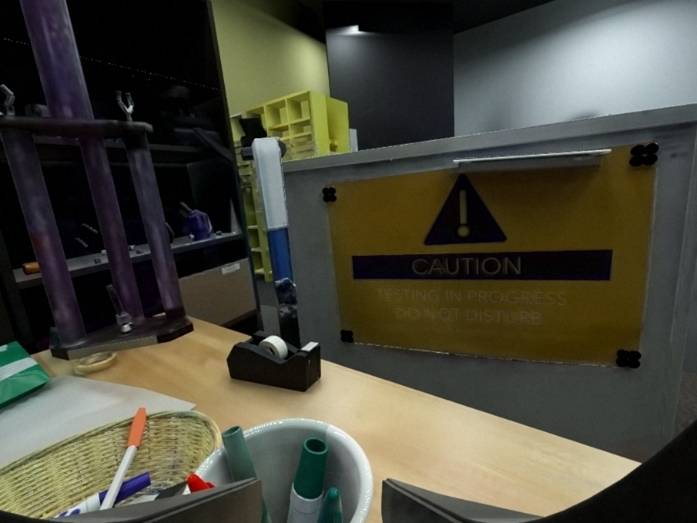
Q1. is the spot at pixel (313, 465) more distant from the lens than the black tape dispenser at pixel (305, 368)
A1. no

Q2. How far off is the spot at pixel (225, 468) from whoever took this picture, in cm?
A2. I'd estimate 17.9 cm.

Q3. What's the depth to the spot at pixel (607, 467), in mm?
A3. Somewhere near 310 mm.

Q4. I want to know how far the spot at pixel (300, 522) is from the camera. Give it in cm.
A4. It's about 17.9 cm away.

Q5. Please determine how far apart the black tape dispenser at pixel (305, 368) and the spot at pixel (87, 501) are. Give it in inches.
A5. Just about 9.8 in.

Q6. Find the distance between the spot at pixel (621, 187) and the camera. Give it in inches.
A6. 34.6 in or so.

